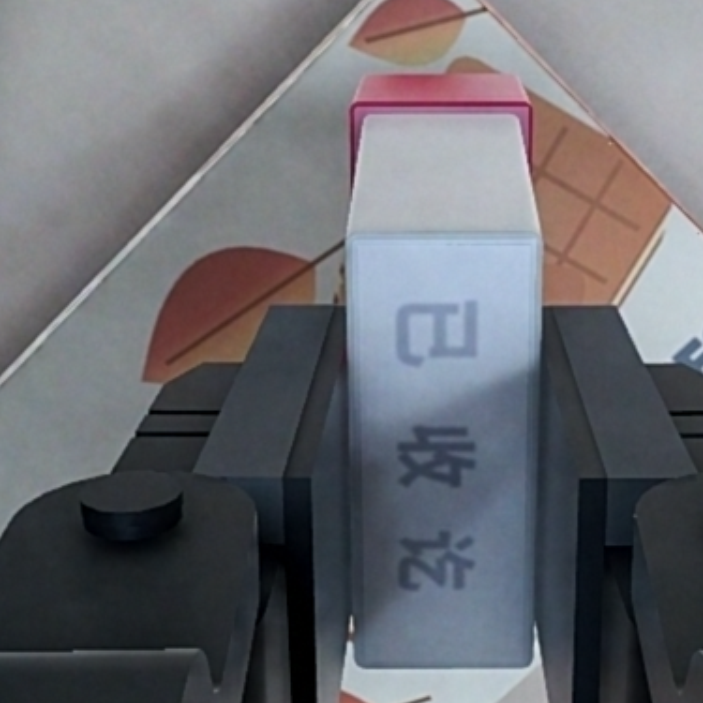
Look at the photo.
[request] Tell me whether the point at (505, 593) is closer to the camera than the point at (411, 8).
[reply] Yes
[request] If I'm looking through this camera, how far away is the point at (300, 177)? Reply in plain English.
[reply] Relative to the camera, the point at (300, 177) sits at a depth of 18.4 cm.
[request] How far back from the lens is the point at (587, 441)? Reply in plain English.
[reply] The camera sees the point at (587, 441) at a depth of 7.9 cm.
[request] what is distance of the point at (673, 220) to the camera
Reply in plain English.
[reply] Relative to the camera, the point at (673, 220) sits at a depth of 18.3 cm.
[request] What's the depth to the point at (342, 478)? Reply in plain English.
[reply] In this image, the depth of the point at (342, 478) is roughly 9.6 cm.
